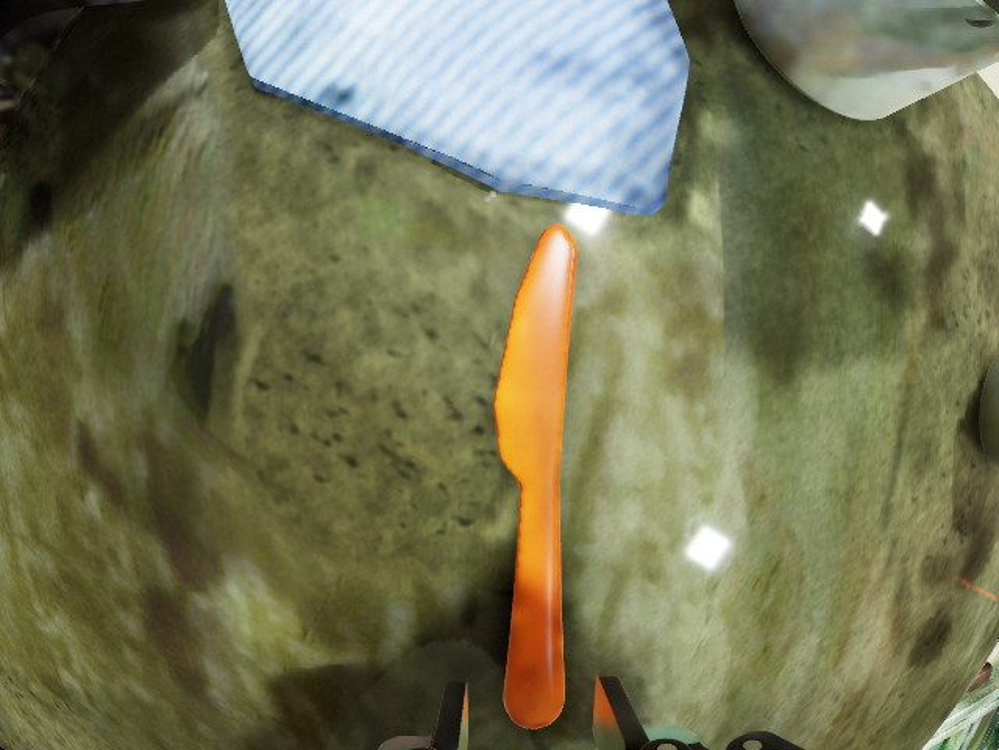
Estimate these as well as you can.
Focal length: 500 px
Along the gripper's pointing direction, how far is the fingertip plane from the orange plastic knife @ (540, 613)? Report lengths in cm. roughly 1.7 cm
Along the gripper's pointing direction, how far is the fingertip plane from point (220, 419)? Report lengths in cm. roughly 1.7 cm
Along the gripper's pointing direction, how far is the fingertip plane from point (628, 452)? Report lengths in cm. roughly 1.9 cm
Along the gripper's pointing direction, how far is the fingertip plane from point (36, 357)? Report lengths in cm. roughly 1.3 cm
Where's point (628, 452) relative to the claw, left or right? right
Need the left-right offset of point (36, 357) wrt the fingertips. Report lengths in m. left 0.211 m
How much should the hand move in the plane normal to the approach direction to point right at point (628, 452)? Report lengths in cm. right 3.1 cm, up 7.7 cm
